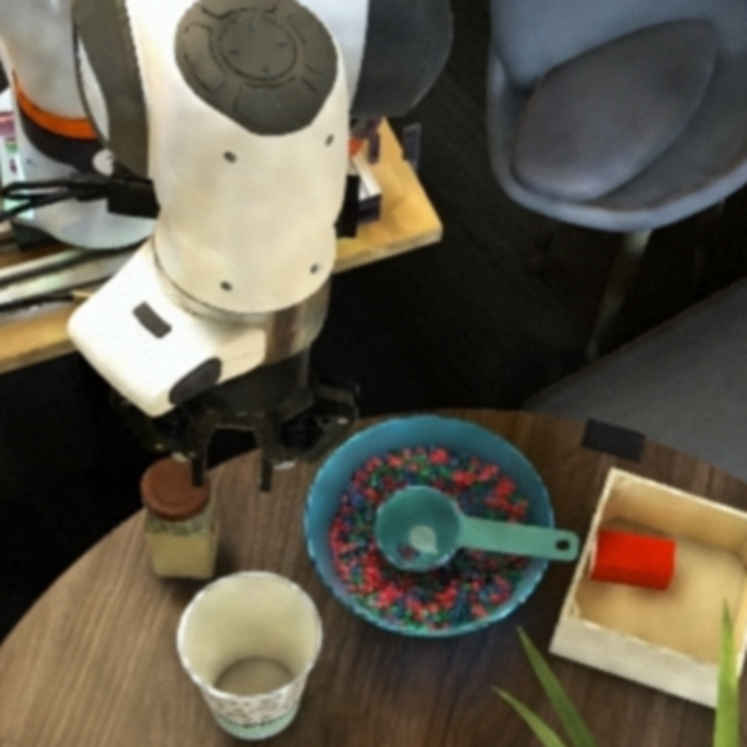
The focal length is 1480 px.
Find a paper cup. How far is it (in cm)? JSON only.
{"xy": [232, 620], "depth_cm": 98.9}
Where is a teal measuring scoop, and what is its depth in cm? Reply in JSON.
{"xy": [418, 528], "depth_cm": 106.8}
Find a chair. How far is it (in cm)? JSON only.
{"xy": [637, 15], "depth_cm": 223.3}
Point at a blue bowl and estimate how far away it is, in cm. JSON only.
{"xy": [458, 432], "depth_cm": 109.2}
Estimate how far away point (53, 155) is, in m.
1.307
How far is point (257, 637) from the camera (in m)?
1.016
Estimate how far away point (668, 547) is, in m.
1.103
